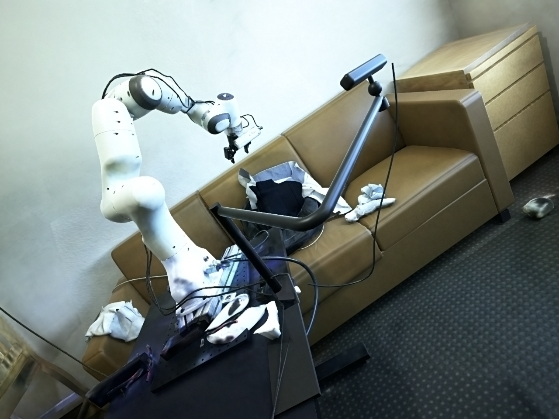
**Say the depth of pixel (144, 137). Answer in m. Round it.**
1.8 m

**In this image, is pixel (90, 310) over 1 m away from the camera?**
yes

**From the camera's viewpoint, is pixel (403, 153) closer in than the white sock at (372, 206)?**
no

**I'm trying to tell which is farther from the camera, pixel (261, 63) or the white cloth at (127, 319).**
pixel (261, 63)

**What depth does the camera see pixel (140, 118) at? Answer in m. Round it.**
1.7 m

**The white sock at (372, 206) to the white cloth at (127, 319), how far? Answer in m. Round it.**
1.2 m

**How far away from the viewer does pixel (405, 238) sit? Answer in m. Round it.**
1.5 m

